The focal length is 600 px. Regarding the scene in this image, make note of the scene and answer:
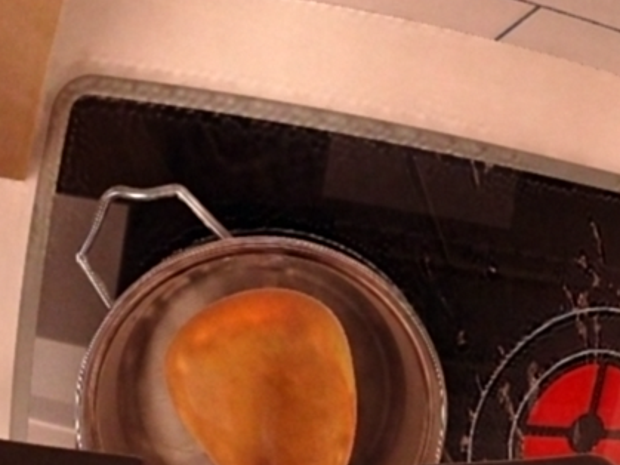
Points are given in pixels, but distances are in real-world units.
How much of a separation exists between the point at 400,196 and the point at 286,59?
5.6 centimetres

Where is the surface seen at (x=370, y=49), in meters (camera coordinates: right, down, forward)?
(0.020, -0.059, 0.186)

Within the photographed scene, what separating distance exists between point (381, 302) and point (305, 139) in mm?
56

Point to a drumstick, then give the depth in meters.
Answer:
[261, 381], 0.129 meters

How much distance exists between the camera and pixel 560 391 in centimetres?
18.8

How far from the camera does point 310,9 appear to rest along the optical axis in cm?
18.4

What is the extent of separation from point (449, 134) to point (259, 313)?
0.09 m

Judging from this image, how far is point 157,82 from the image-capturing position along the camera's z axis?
0.18 meters

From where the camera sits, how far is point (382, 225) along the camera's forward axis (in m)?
0.18

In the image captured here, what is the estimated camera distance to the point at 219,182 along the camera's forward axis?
0.18 metres

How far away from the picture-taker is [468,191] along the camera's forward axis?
18.5 centimetres

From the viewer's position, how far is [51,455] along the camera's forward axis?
0.150 feet

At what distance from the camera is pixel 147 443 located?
0.582ft

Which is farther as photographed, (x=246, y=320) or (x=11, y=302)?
(x=11, y=302)

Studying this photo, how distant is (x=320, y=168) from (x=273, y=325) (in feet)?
0.21

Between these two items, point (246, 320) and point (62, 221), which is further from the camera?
point (62, 221)

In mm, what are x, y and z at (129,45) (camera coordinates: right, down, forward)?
(-58, -60, 180)
